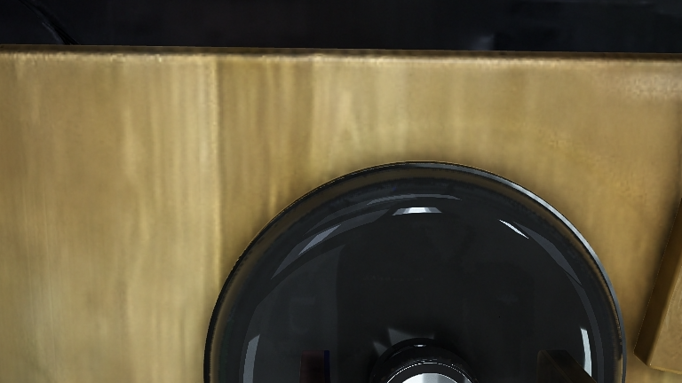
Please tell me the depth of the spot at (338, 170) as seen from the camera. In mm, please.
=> 185
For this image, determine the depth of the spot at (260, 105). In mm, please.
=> 182
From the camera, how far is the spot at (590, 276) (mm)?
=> 180
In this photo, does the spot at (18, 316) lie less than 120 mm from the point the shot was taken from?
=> no
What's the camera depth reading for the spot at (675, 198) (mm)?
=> 190
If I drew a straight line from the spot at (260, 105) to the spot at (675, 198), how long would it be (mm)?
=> 124
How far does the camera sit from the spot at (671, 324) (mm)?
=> 187
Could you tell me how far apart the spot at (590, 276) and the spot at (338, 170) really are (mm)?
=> 76
